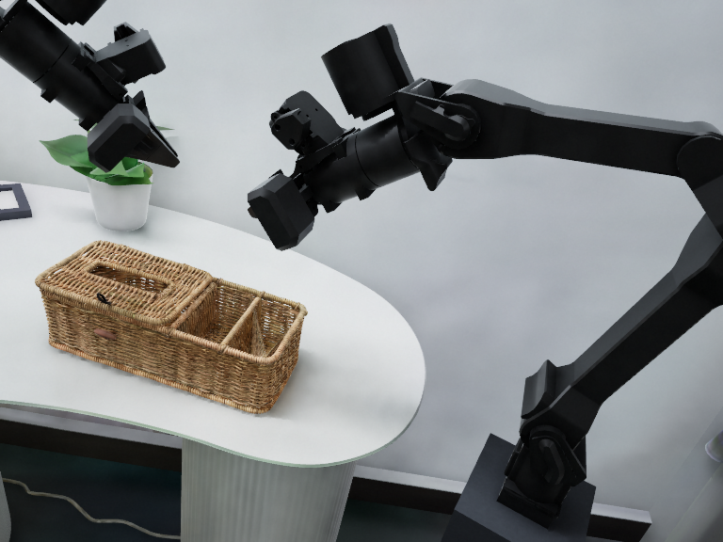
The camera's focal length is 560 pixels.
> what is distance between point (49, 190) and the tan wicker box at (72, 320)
About 19.7 inches apart.
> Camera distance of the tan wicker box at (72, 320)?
The depth is 27.3 inches.
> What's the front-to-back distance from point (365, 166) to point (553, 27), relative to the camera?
15.5 inches behind.
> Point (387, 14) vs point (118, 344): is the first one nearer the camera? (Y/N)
N
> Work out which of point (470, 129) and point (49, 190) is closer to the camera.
That's point (470, 129).
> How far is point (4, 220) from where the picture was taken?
I'd say 37.7 inches.
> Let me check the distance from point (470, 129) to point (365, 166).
The distance is about 4.1 inches.
